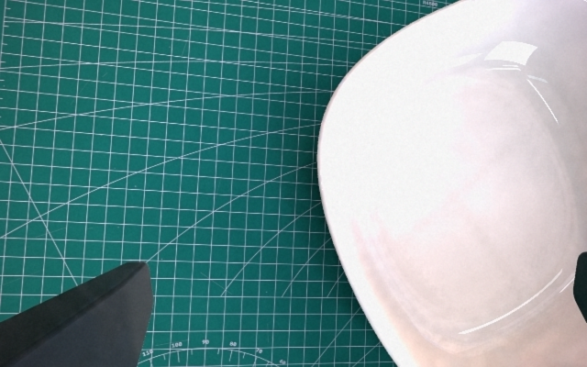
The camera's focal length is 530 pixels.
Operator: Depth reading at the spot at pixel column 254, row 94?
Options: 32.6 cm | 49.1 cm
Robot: 32.6 cm
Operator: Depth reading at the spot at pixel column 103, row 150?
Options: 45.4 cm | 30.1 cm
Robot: 30.1 cm
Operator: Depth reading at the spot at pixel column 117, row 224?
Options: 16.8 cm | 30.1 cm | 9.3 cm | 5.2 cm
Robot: 30.1 cm
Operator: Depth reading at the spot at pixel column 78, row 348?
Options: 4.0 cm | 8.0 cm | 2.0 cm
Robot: 8.0 cm
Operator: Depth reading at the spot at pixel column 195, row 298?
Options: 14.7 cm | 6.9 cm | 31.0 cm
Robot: 31.0 cm
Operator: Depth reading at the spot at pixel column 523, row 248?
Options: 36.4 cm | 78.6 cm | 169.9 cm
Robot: 36.4 cm
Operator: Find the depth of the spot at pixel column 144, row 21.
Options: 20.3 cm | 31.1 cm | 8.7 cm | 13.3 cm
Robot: 31.1 cm
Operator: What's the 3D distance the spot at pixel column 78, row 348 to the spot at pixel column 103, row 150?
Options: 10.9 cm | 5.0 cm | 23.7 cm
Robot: 23.7 cm
